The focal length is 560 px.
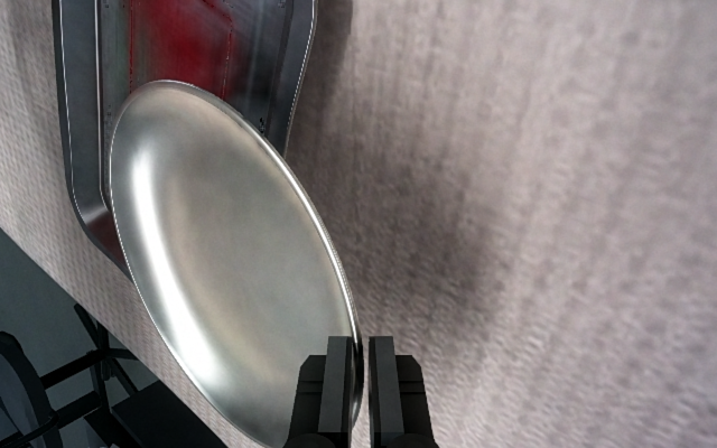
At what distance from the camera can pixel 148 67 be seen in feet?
0.94

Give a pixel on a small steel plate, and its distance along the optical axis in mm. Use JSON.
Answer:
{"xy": [193, 258], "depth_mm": 226}

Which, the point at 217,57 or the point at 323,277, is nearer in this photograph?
the point at 323,277

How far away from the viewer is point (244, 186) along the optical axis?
183mm

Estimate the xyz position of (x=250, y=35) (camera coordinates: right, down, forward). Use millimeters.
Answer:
(-44, -76, 227)

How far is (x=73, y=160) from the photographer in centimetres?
36.0

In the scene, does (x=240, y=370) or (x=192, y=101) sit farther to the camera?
(x=240, y=370)

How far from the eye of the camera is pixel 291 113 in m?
0.21

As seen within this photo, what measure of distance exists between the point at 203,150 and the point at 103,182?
8.34 inches

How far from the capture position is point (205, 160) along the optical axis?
19.4 cm

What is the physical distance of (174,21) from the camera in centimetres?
25.9

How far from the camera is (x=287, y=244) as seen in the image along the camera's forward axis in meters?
0.18

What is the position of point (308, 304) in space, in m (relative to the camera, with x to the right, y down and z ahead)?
(-0.016, 0.026, 0.182)

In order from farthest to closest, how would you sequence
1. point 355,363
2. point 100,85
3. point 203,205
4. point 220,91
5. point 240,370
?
point 100,85 → point 220,91 → point 240,370 → point 203,205 → point 355,363

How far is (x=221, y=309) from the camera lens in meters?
0.23

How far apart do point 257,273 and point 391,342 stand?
0.07 metres

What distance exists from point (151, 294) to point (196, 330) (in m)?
0.03

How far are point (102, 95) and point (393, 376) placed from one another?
27.4 centimetres
